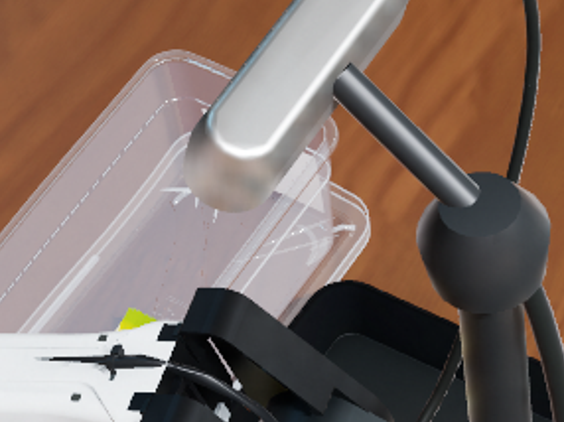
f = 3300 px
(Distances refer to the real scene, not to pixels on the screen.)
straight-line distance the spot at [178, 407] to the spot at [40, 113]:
64cm
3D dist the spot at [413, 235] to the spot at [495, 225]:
112cm
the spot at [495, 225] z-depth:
86cm
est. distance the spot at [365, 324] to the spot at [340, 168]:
13cm
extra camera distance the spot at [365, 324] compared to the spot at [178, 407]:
46cm
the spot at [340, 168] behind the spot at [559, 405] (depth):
110cm
